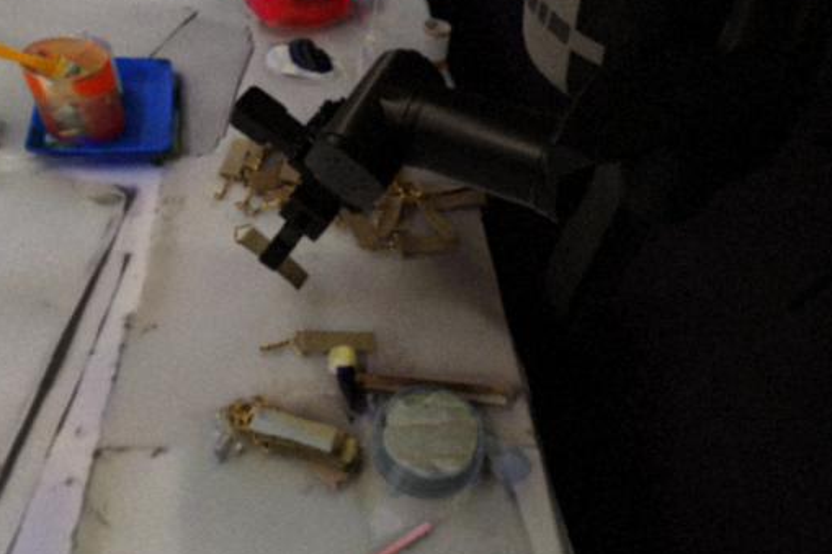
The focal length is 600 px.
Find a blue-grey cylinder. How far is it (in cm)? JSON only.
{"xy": [447, 451], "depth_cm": 72.9}
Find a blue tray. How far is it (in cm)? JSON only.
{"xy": [144, 90], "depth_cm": 115.8}
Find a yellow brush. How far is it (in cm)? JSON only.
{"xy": [51, 64], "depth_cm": 95.3}
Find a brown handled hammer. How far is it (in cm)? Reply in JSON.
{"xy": [487, 396], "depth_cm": 82.4}
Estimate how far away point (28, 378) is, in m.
0.762
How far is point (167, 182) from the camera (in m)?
1.017
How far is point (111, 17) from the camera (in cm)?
130.6
